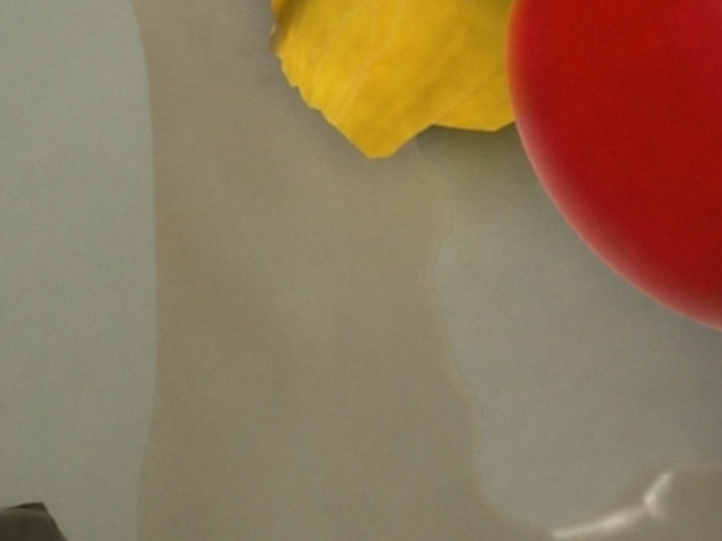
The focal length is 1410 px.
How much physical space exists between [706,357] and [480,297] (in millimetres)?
37

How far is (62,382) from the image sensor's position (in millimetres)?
228

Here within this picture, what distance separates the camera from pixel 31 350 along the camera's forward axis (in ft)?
0.753

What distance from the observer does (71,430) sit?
225 millimetres

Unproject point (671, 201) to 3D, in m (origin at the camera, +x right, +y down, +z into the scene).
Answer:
(0.034, -0.008, 0.152)

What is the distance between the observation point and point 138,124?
239 mm

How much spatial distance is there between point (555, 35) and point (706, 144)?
0.023m

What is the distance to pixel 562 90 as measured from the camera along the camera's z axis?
0.158 meters

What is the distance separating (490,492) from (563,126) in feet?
0.254

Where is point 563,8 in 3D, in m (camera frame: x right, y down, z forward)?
(0.023, -0.029, 0.156)

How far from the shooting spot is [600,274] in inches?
8.94

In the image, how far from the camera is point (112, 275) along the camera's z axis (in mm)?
232

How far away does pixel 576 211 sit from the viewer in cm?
16.8

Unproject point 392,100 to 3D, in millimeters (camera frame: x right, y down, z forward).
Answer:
(5, -26, 217)

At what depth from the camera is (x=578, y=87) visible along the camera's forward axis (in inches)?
6.13
